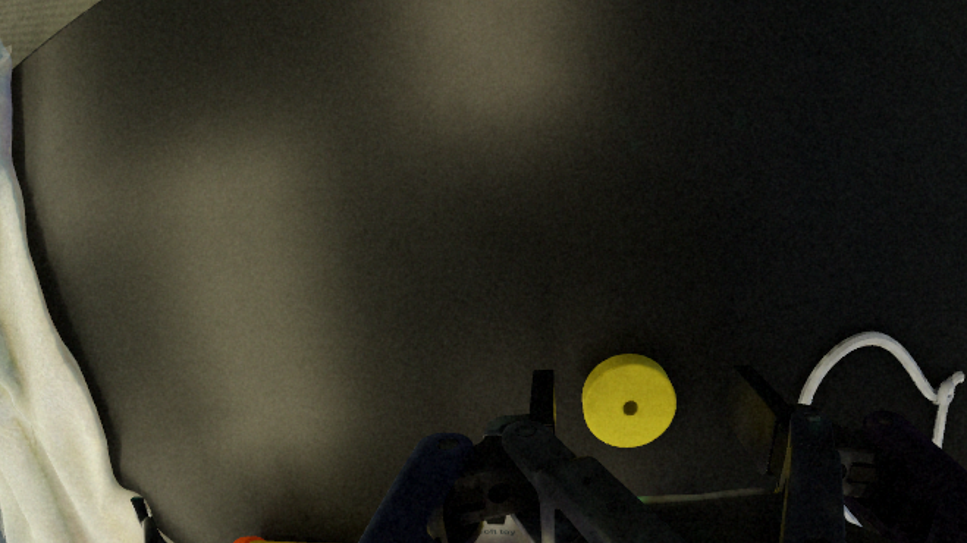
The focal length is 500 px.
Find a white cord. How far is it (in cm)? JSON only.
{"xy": [875, 338], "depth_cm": 17.3}
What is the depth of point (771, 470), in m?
0.132
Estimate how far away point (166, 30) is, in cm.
13.4
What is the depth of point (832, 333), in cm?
17.9
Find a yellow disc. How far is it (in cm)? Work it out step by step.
Pixel: (627, 413)
Opposite edges: (582, 400), (676, 400)
Apparent size = 676 - 582 = 94 px
Actual size ≈ 3.4 cm
Distance = focal length * actual size / apparent size = 500 * 3.4 / 94 = 18.1 cm
